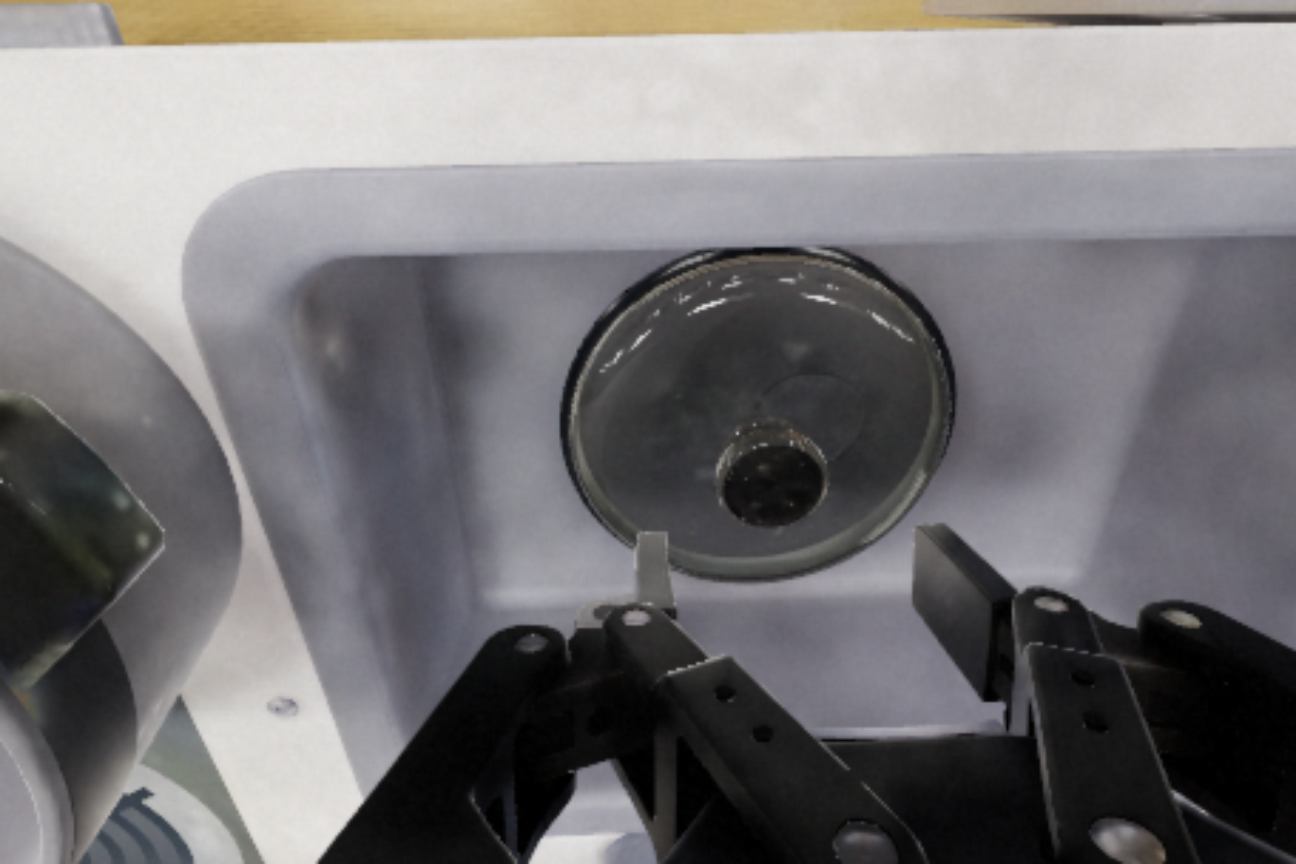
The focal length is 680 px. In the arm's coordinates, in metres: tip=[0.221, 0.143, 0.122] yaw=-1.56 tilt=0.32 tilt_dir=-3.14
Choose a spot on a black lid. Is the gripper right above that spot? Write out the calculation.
Black lid: pixel (737, 373)
Where the gripper would land: (769, 496)
Error right in the image ~ -0.009 m
Error up in the image ~ 0.031 m
Image right, in the arm's axes = (cos(yaw), sin(yaw)) = (cos(-1.56), sin(-1.56)) = (0.011, -1.000)
Image up, in the arm's axes = (-sin(yaw), cos(yaw)) = (1.000, 0.011)
Move = error right * image right + error up * image up = -0.009 * (0.011, -1.000) + 0.031 * (1.000, 0.011) = (0.031, 0.009) m
Goal = tip + move = (0.221, 0.143) + (0.031, 0.009) = (0.252, 0.152) m
Distance to move = sqrt(0.031**2 + 0.009**2) = 0.032 m
Lined up (within 0.02 m)? 0.032 >= 0.02, so no
